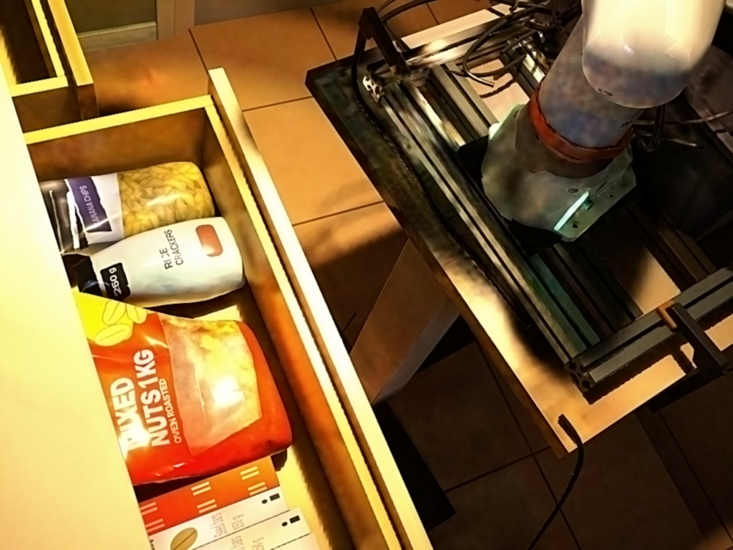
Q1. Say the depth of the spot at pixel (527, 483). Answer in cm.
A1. 171.2 cm

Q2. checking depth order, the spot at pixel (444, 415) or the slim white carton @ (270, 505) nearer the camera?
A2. the slim white carton @ (270, 505)

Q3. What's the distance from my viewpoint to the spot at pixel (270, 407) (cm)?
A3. 85.5 cm

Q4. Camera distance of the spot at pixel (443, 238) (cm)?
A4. 102.6 cm

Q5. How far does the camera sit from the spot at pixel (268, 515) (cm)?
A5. 78.4 cm

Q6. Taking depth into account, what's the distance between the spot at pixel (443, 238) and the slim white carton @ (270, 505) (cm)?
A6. 41.8 cm

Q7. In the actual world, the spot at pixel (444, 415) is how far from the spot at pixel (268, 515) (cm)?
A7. 100.1 cm

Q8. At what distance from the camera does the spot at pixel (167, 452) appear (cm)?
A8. 80.0 cm

